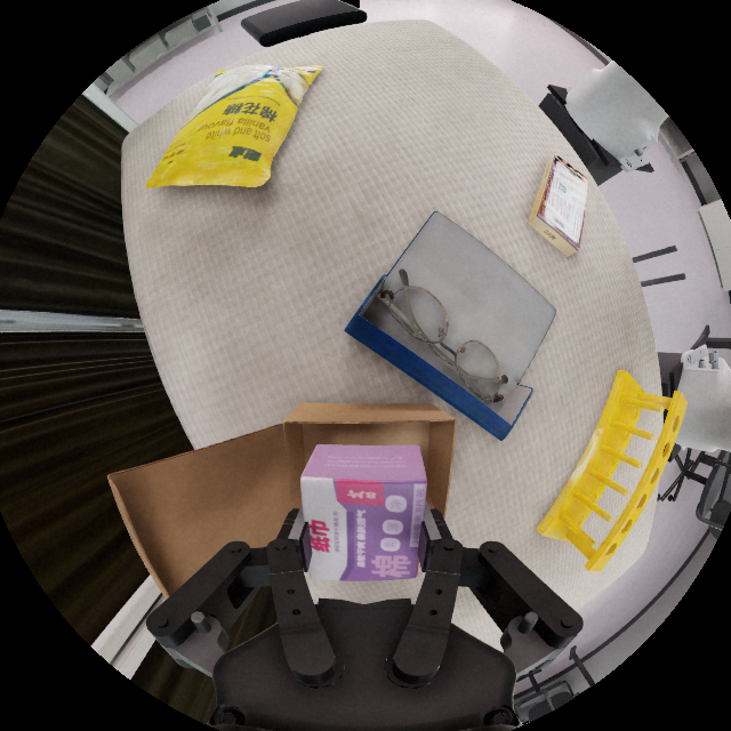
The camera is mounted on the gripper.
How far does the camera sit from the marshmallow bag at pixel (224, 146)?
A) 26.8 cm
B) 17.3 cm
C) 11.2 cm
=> B
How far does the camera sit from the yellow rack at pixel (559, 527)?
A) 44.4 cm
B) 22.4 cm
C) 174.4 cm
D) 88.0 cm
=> B
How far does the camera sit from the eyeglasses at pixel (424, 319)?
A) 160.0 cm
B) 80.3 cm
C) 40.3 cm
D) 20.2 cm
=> D
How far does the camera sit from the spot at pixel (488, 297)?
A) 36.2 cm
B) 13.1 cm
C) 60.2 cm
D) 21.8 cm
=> D
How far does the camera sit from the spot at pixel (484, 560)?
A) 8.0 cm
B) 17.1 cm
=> A
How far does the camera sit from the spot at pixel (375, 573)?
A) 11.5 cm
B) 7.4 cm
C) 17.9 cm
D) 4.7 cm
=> A
